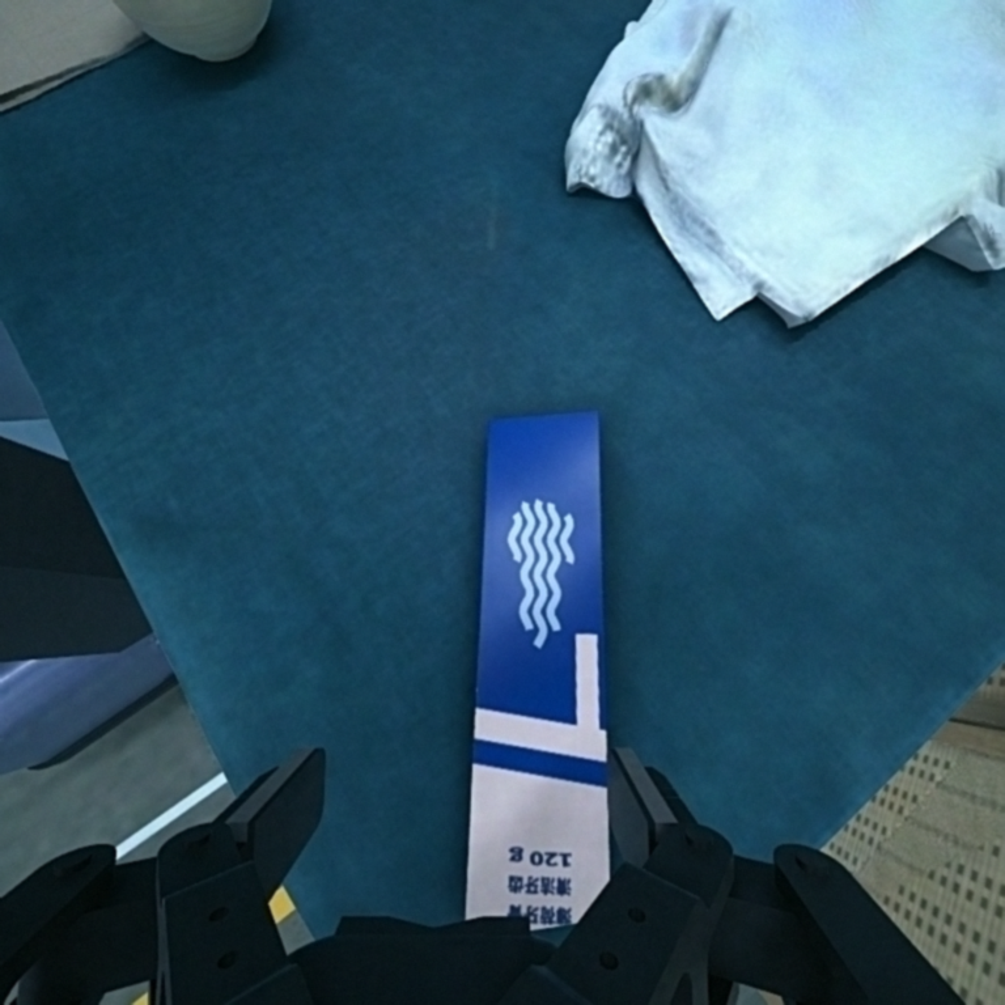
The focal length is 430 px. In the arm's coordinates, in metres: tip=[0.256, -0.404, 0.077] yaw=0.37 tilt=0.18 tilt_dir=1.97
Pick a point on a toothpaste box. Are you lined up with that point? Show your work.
Toothpaste box: at (552, 783)
Going straight down, the gripper lands at: (475, 737)
Error right in the picture ≈ 0.031 m
Error up in the picture ≈ -0.016 m
Picture right, in the arm's axes = (cos(yaw), sin(yaw)) = (cos(0.37), sin(0.37)) = (0.932, 0.362)
Picture up, in the arm's axes = (-sin(yaw), cos(yaw)) = (-0.362, 0.932)
Move = error right × picture right + error up × picture up = 0.031 × (0.932, 0.362) + (-0.016) × (-0.362, 0.932) = (0.035, -0.004) m
New position = tip + move = (0.256, -0.404) + (0.035, -0.004) = (0.291, -0.408) m
Distance to move = √(0.035² + (-0.004)²) = 0.035 m
Lined up (within 0.02 m)? 0.035 ≥ 0.02, so no
